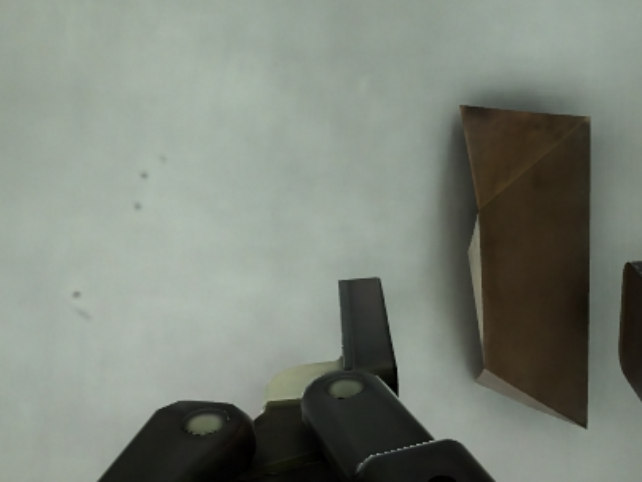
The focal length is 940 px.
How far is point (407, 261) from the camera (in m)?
0.202
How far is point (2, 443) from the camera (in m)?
0.217
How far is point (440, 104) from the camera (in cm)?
18.9
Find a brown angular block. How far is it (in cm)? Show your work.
Pixel: (547, 365)
Opposite edges: (525, 111), (525, 405)
Size in the image = 405 - 111 = 294 px
Physical size ~ 6.0 cm
Distance = focal length * physical size / size in the image = 940 * 6.0 / 294 = 19.2 cm
